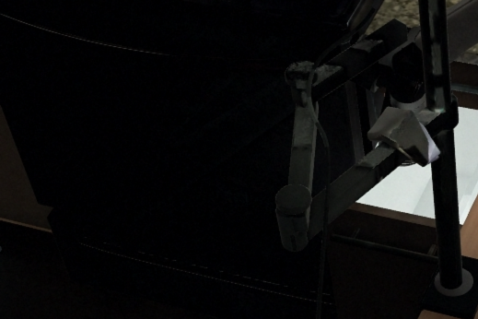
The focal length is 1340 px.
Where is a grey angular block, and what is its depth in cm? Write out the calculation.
Position in the image: (395, 128)
Edge pixels: (377, 118), (439, 149)
Span in the image = sqrt((439 - 377)^2 + (149 - 118)^2) = 69 px
Actual span ≈ 8.5 cm
Distance from the camera = focal length * actual span / span in the image = 1340 * 8.5 / 69 = 165.1 cm
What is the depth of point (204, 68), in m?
2.182
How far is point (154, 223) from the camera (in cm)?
264.5
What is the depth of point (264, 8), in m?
2.133
